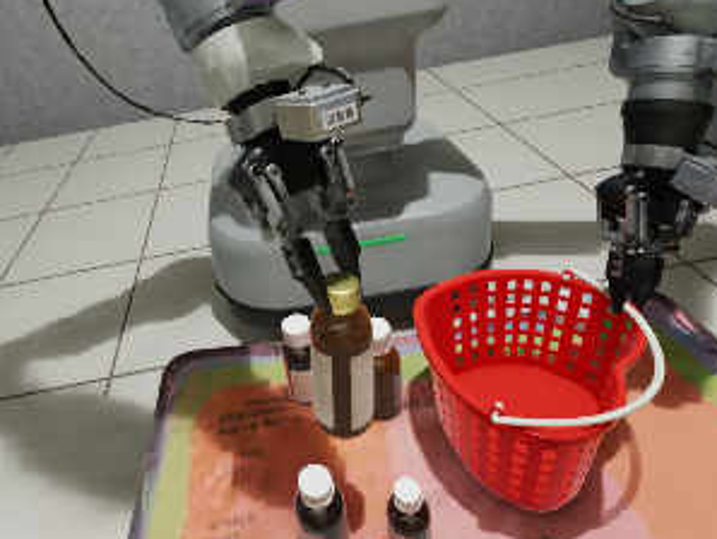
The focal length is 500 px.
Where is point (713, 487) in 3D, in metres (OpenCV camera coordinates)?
(0.293, 0.175, 0.546)

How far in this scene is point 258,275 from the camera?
0.906m

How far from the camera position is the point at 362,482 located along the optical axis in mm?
543

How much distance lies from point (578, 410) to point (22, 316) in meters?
1.177

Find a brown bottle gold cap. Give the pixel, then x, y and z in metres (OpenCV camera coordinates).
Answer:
(342, 354), at (-0.020, 0.055, 0.381)

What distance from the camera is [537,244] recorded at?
126.1 centimetres

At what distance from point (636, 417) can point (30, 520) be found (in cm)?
84.9

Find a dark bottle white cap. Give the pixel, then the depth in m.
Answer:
[417, 528], 0.451 m

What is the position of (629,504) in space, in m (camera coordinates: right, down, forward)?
(0.220, 0.190, 0.533)

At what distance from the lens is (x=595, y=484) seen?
54.5cm

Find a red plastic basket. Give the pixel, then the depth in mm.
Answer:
(496,410), 438 mm

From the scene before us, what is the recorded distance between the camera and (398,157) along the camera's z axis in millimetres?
1053

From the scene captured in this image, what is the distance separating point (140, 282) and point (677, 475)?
3.541 feet

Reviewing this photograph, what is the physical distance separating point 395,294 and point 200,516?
555 mm

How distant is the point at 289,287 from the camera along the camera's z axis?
0.925 metres

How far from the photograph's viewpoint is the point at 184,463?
0.555 metres

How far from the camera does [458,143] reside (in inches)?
66.93

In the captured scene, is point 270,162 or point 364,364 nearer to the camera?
point 270,162
